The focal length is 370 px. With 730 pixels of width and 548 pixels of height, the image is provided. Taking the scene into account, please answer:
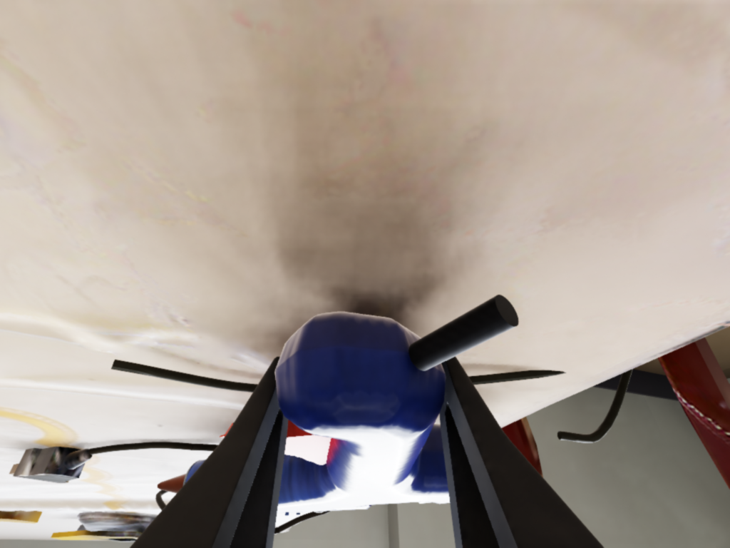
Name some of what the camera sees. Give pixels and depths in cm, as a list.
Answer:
- blue hot glue gun (351,439): 9.7 cm
- black power cord (99,449): 24.0 cm

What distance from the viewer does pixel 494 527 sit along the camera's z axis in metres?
0.07

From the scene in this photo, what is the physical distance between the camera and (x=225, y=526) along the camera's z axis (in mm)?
73

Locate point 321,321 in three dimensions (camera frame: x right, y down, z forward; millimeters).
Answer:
(-11, 13, 99)

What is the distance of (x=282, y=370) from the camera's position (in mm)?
97

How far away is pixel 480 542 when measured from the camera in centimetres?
9.9

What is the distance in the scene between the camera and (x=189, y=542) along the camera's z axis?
0.07m

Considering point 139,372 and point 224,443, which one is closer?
point 224,443

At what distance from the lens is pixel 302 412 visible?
0.09m

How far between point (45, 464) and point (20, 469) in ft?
0.06

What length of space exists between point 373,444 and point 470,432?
0.03m

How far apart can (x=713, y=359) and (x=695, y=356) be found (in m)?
0.02

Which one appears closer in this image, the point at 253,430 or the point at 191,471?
the point at 253,430

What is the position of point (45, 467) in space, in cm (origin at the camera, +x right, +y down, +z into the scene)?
(-20.3, 12.3, 23.7)

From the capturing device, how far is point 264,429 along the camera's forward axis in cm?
9.6

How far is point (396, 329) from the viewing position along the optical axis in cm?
10.0

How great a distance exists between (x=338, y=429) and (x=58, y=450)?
0.26 metres

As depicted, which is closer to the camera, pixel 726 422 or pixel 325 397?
pixel 325 397
